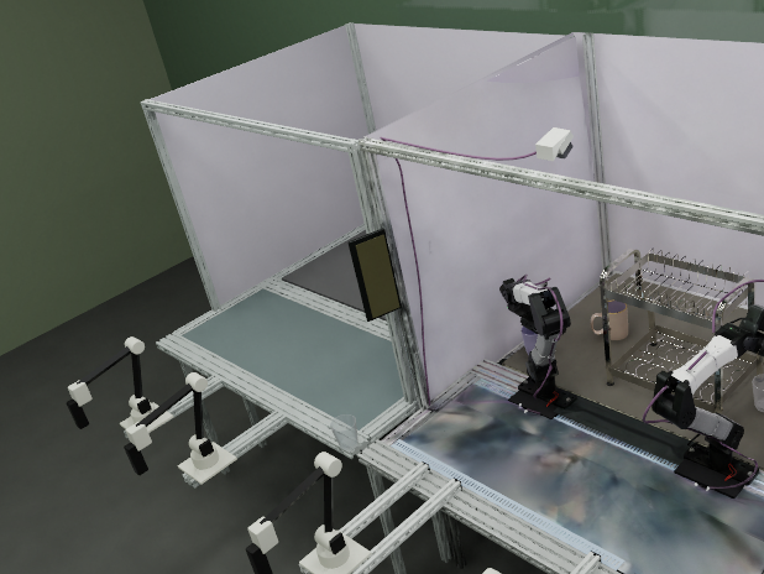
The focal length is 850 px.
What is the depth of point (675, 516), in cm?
225.2
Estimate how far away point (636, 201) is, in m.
1.81
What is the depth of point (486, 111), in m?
2.76
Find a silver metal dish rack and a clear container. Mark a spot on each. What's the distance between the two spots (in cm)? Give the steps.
Silver metal dish rack: pixel (610, 295), depth ≈ 258.0 cm
Clear container: pixel (349, 428), depth ≈ 265.4 cm
Difference in the image plane ≈ 90.0 cm
Depth difference = 265.4 − 258.0 = 7.4 cm
Distance = √(difference in the image plane² + depth difference²) = √(90.0² + 7.4²) = 90.3 cm
